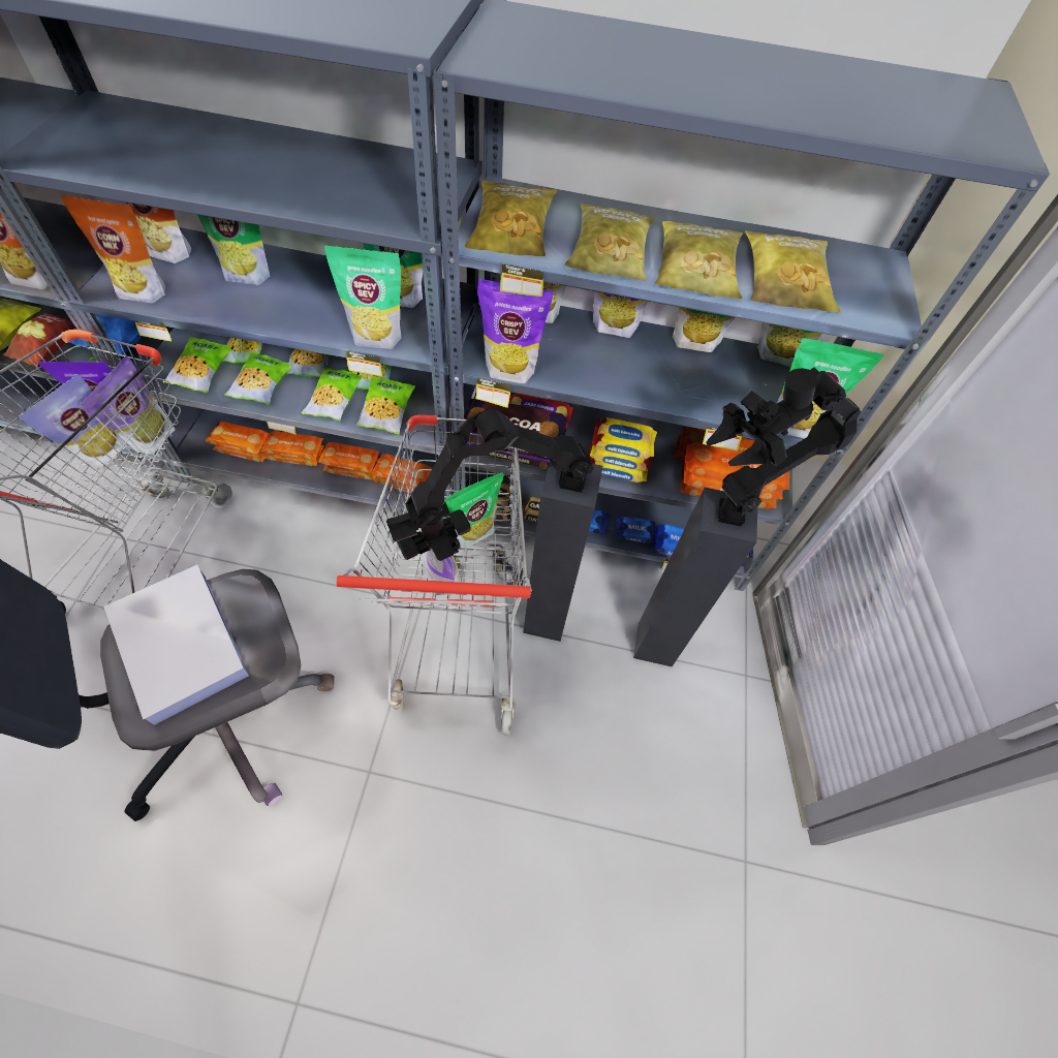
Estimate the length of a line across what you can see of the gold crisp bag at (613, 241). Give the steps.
True size ≈ 16.1 cm
Edge pixels: (579, 236), (644, 247)
Size in the image = sqrt((644 - 579)^2 + (247 - 236)^2) = 66 px
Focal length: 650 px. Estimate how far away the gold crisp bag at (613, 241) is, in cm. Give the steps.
Depth = focal length * true size / size in the image = 650 * 16.1 / 66 = 158.6 cm
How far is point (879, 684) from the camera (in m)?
1.732
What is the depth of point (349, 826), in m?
1.981
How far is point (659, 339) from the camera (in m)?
1.989
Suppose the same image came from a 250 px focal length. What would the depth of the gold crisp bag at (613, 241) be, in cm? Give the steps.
Depth = focal length * true size / size in the image = 250 * 16.1 / 66 = 61.0 cm
